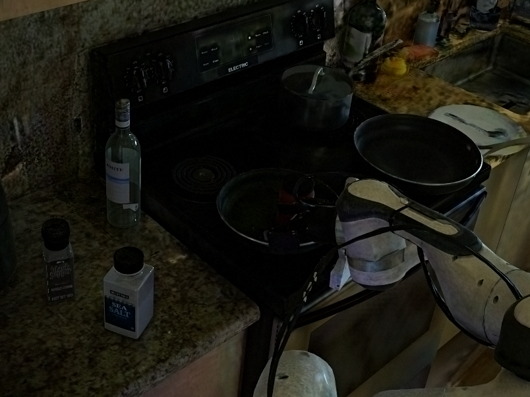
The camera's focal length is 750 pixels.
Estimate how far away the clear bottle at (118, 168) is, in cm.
160.7
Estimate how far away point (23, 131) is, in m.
1.673
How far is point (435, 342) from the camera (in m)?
2.188
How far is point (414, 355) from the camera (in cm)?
210.4
